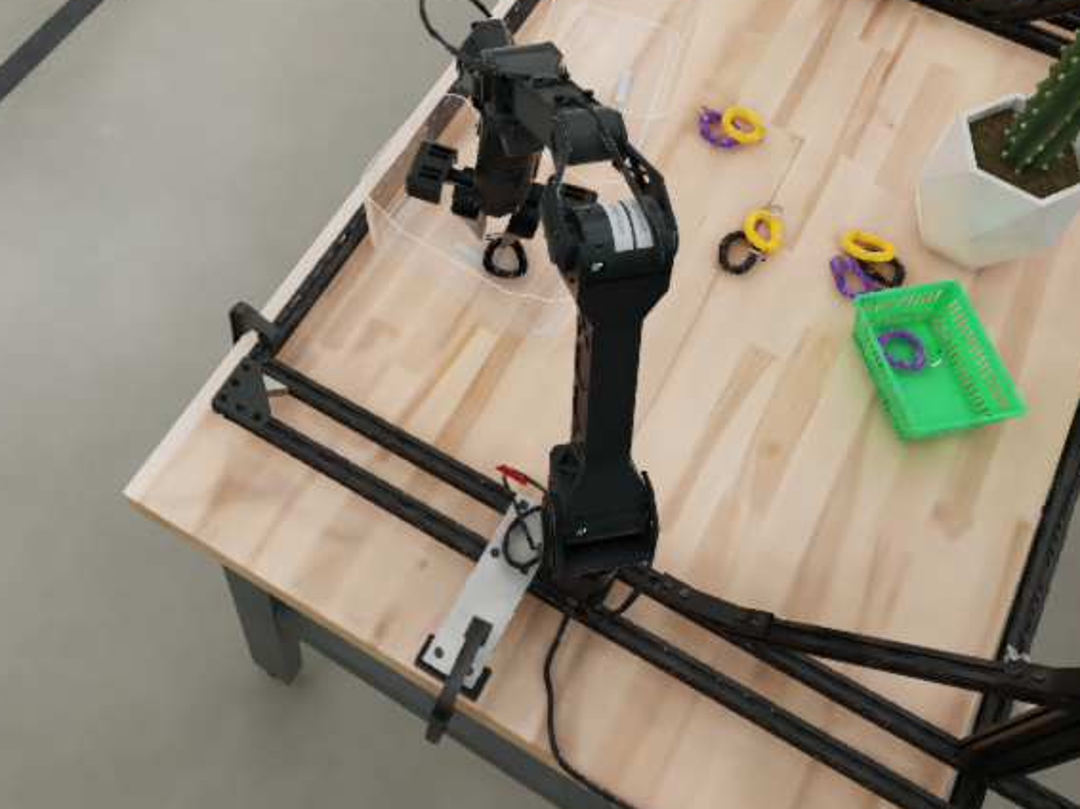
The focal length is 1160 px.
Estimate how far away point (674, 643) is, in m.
1.06
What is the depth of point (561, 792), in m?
1.40
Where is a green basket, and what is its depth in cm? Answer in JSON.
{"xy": [928, 397], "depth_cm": 118.5}
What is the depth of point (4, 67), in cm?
251.2
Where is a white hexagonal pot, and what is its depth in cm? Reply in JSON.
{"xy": [996, 182], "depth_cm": 114.6}
